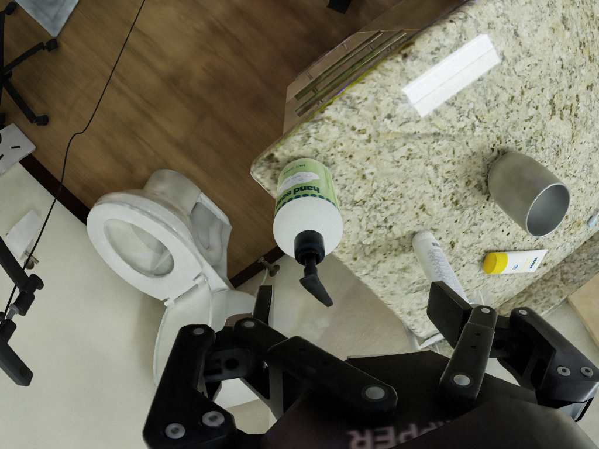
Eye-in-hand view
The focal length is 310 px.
**Question:** How far is the toilet seat near 112,209 from me, looking through this camera?
**Answer:** approximately 86.3 centimeters

**Question:** camera to the office chair near 26,110 distance pls
**Answer:** approximately 93.2 centimeters

**Question:** What's the distance to the grey cup near 525,183 from the camera position?
**Answer:** approximately 29.7 centimeters

**Question:** distance from camera to point 472,100?
**Answer:** approximately 32.3 centimeters

**Question:** Distance from camera to the green soap pump bottle near 313,185: does it exceed 50 centimeters? Write 1 for yes and 0 for no.
**Answer:** 0

**Question:** From this vantage point, how far off is point 55,275?
**Answer:** approximately 101.0 centimeters

**Question:** Give the 3D distance separating the office chair near 26,110 and the grey cup near 525,183.
**Answer:** approximately 169.8 centimeters

